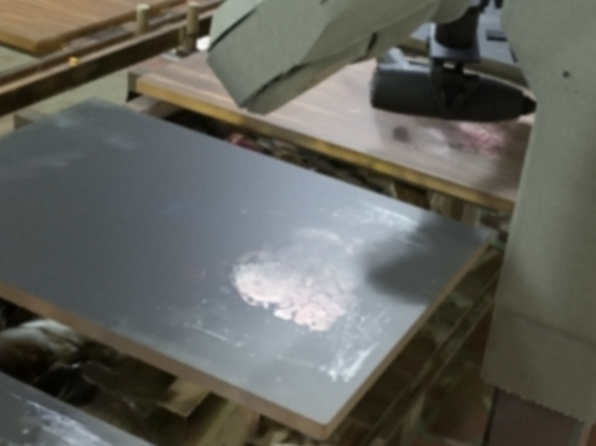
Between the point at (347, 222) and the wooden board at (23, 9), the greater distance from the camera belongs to the wooden board at (23, 9).
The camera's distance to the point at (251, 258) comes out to one thousand eighty-six millimetres.
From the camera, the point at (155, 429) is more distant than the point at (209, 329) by five hundred twenty-two millimetres.
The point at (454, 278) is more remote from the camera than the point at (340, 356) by one hundred forty-five millimetres.
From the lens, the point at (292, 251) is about one thousand one hundred six millimetres away.
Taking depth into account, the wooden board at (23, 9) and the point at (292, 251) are eight hundred seventy-six millimetres apart.
